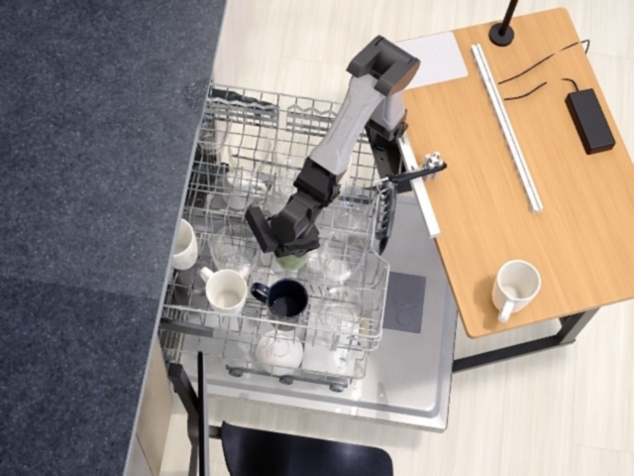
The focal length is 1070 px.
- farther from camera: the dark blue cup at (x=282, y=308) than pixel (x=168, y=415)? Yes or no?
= no
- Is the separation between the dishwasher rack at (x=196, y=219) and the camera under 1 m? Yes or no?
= no
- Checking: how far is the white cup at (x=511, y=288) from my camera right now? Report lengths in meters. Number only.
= 2.13
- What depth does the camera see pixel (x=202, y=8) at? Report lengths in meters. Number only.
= 2.24
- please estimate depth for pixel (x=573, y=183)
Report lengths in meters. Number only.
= 2.24
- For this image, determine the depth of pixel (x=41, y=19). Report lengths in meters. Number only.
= 2.20
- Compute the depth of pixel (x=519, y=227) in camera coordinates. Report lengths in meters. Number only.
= 2.19
